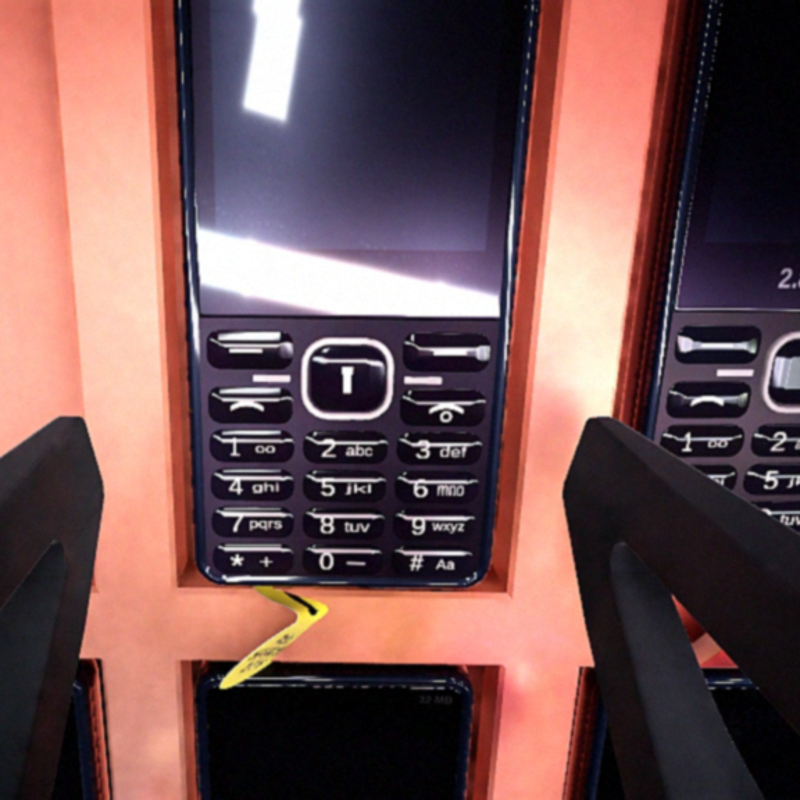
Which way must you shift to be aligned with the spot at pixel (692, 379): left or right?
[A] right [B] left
[A]
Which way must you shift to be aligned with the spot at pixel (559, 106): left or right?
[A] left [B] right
[B]
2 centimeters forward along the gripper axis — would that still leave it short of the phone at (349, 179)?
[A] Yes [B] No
[A]
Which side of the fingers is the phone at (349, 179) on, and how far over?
right: 0.3 centimeters
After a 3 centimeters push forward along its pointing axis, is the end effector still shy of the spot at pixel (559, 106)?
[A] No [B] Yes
[B]
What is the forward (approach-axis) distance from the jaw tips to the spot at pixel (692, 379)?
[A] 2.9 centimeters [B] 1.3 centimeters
[A]
